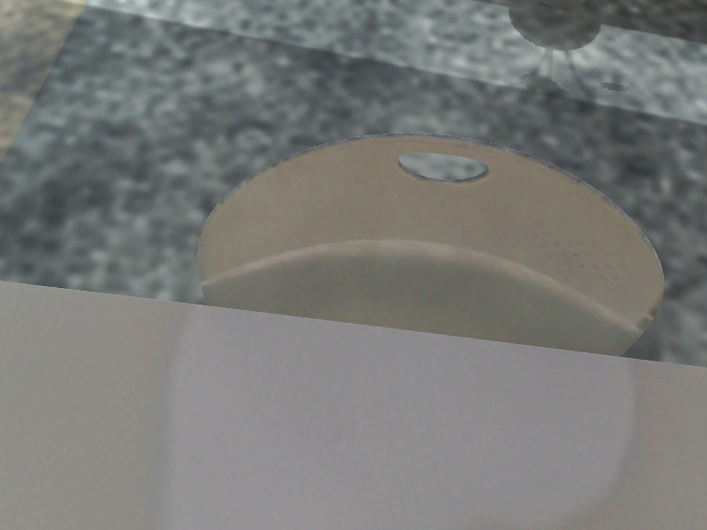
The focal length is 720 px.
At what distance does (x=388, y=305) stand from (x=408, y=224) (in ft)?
0.522

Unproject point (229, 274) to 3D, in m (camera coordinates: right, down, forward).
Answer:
(-0.121, 0.009, 0.702)

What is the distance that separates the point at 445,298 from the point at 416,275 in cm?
5.3

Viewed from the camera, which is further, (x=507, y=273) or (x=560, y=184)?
(x=507, y=273)

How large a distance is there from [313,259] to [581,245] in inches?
10.52

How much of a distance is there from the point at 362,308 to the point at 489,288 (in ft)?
0.519

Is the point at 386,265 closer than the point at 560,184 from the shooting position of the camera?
No

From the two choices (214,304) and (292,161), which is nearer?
(292,161)

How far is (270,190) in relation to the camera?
2.084ft

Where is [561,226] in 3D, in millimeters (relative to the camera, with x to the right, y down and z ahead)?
(193, -36, 669)

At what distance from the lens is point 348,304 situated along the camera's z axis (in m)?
0.847

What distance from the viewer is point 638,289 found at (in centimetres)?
65.7

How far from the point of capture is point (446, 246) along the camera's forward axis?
0.752 metres

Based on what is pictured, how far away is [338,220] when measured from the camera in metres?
0.708

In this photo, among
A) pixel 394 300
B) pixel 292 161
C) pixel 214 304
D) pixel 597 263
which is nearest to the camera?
pixel 292 161

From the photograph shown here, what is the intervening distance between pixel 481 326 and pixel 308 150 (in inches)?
13.68

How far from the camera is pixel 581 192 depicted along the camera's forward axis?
0.626 metres

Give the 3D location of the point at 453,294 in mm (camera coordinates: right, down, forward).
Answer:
(114, 34, 822)

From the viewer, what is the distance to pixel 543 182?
25.16 inches

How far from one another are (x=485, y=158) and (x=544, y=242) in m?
0.114

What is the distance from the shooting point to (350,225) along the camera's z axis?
0.720m

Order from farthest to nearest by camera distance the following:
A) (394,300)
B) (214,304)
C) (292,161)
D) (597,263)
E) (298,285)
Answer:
(394,300), (298,285), (214,304), (597,263), (292,161)

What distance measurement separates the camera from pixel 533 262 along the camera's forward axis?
0.725 meters
